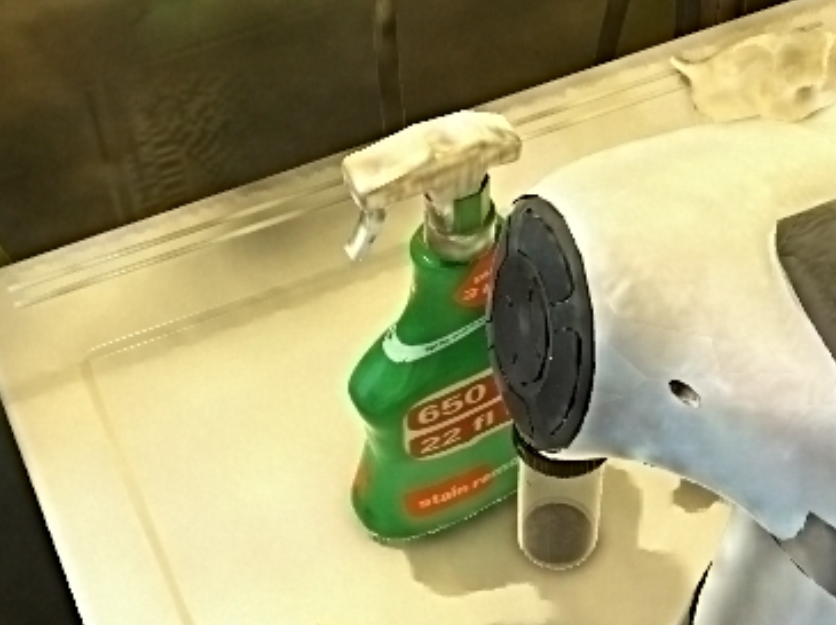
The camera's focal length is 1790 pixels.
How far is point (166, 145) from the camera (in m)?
1.435
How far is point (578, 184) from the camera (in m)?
0.466
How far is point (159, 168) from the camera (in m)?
1.451
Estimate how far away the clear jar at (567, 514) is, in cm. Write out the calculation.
Physical size: about 4.1 cm
Opposite edges: (517, 511), (600, 516)
Size in the image = sqrt((600 - 517)^2 + (516 - 511)^2) = 83 px
Distance from the camera = focal length * physical size / size in the image = 1790 * 4.1 / 83 = 88.4 cm
